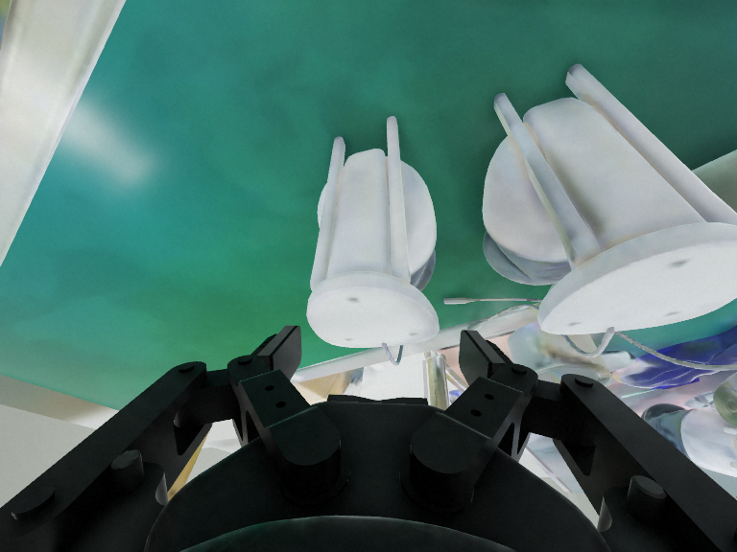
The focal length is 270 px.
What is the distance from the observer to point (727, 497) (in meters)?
0.052

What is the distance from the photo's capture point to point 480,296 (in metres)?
0.335

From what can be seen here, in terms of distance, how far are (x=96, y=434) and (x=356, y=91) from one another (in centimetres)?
22.1

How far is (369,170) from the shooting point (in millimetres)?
174

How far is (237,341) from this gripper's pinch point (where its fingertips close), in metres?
0.410

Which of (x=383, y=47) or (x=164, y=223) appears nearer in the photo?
(x=383, y=47)

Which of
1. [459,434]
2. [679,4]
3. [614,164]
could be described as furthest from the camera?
[679,4]

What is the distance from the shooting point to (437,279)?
320 millimetres

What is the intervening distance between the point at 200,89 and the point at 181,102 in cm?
2.0

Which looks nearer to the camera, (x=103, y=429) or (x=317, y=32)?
(x=103, y=429)

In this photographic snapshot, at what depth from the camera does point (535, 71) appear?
0.176 m

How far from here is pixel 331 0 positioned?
0.161 meters

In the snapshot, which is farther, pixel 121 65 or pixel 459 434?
pixel 121 65

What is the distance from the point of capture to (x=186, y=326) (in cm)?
45.3

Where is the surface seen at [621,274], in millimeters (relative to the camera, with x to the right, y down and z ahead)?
(93, -1, 99)

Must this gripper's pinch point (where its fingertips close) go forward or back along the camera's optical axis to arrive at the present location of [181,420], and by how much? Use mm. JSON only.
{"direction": "back", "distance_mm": 57}

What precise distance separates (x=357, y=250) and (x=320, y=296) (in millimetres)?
32

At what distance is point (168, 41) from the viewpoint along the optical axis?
0.182 meters

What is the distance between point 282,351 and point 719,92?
0.312 meters

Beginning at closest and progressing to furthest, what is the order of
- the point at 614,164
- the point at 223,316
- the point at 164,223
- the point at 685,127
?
the point at 614,164
the point at 685,127
the point at 164,223
the point at 223,316

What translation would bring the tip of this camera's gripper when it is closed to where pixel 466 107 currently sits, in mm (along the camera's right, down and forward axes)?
(65, -157, 43)

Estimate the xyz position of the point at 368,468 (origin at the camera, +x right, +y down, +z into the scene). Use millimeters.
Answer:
(0, 42, 59)

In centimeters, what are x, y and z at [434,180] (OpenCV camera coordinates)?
(5.7, -8.3, 23.4)

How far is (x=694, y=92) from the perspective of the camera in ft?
0.578

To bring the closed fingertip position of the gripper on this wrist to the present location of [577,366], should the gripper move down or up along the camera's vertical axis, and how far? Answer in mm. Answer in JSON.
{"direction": "down", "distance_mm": 68}

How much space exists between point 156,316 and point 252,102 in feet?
1.320

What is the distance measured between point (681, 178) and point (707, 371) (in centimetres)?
45.9
